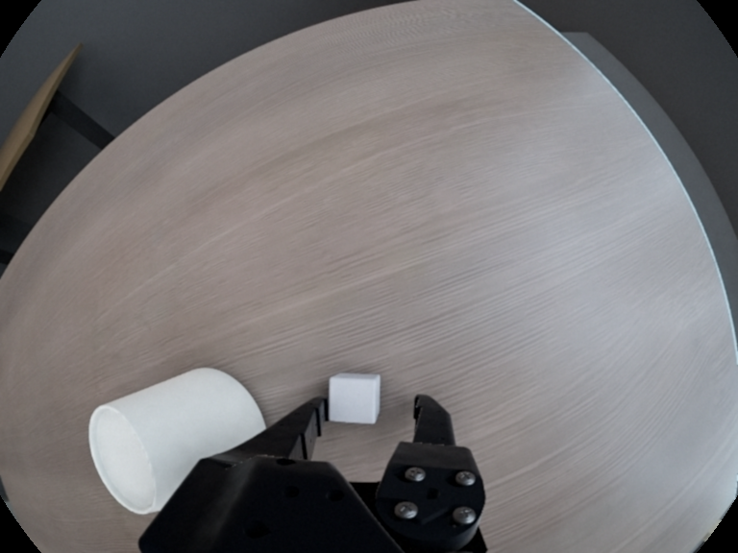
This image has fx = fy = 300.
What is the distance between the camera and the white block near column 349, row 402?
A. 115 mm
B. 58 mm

A

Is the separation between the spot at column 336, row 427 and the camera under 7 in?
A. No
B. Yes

B

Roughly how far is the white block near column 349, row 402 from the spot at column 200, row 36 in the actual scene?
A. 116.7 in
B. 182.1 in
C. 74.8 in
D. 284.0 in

C

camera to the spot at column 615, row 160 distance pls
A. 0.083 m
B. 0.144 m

B

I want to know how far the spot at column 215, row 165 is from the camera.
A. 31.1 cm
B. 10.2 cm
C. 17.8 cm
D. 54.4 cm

C

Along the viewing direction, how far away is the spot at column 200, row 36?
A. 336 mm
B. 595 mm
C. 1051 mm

C

